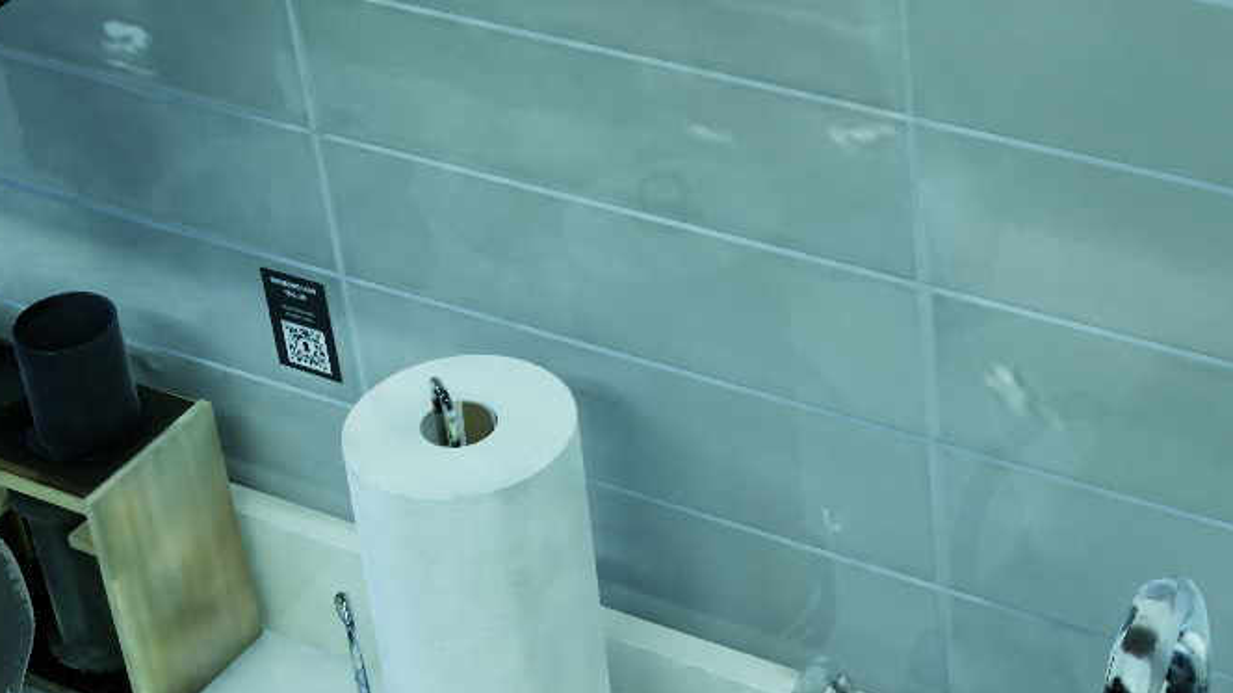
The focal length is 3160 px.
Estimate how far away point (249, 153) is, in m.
1.927
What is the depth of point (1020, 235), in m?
1.617
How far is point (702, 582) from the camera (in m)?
1.912
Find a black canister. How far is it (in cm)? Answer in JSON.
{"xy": [80, 389], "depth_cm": 198.7}
